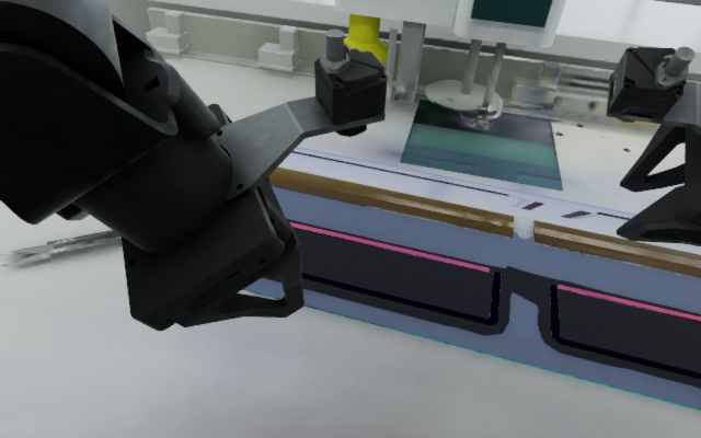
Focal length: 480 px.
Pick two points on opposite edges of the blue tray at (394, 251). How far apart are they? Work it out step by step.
Real size ≈ 12.9 cm
Edge pixels: (469, 349), (512, 189)
Apparent size = √((512 − 469)² + (349 − 189)²) = 166 px
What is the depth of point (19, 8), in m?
0.123
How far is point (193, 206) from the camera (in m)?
0.191
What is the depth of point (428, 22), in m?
0.615
